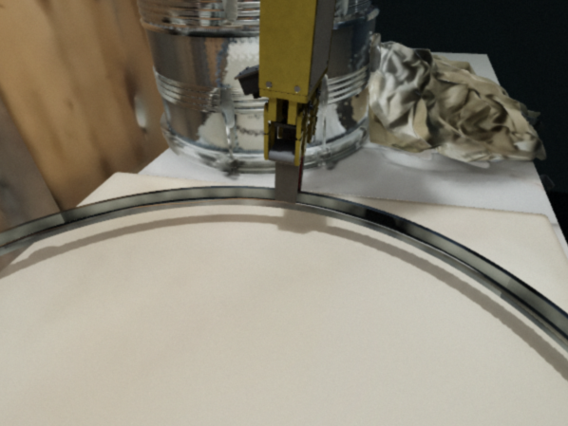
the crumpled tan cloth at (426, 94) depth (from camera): 57.8 centimetres.
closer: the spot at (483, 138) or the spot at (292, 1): The spot at (292, 1).
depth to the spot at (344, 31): 48.5 centimetres.
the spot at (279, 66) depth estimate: 29.2 centimetres.
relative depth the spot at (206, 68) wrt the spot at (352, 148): -11.1 centimetres.
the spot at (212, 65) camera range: 48.0 centimetres.
